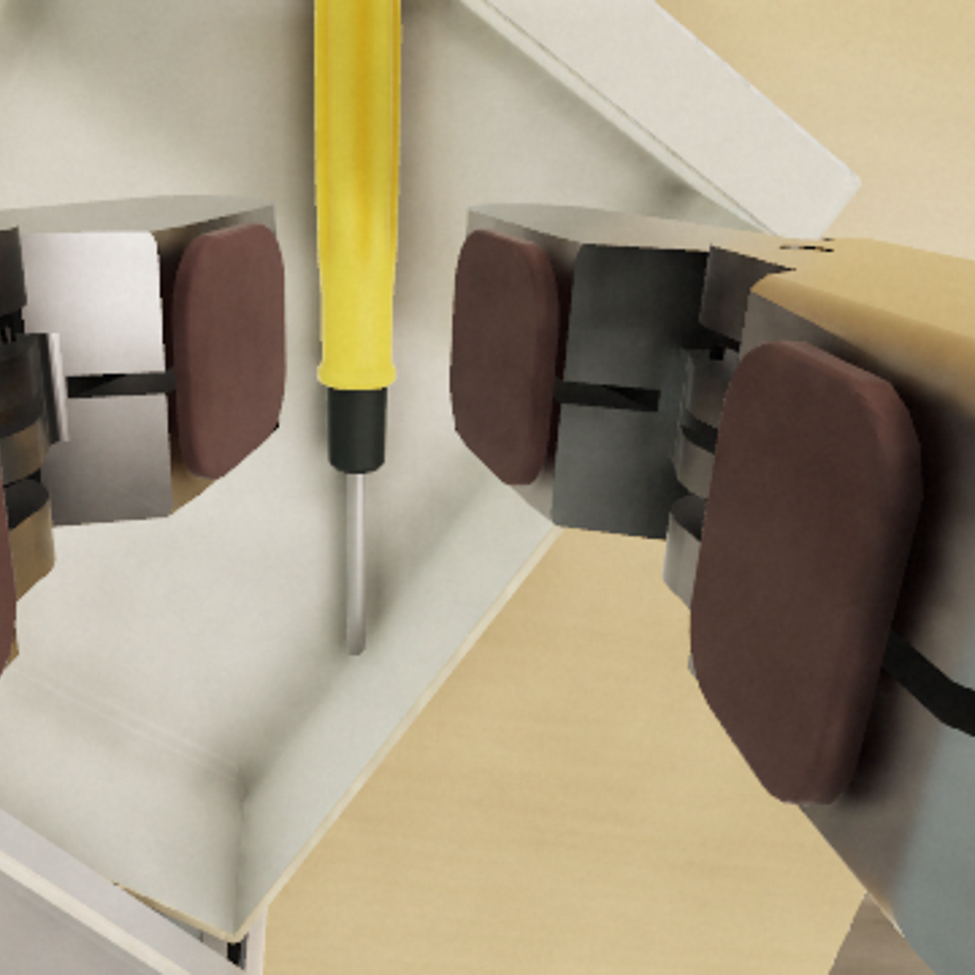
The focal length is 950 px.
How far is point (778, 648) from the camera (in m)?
0.07
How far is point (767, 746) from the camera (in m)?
0.07
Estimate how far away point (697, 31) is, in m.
0.24
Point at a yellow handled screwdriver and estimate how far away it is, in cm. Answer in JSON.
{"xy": [353, 423], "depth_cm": 24.1}
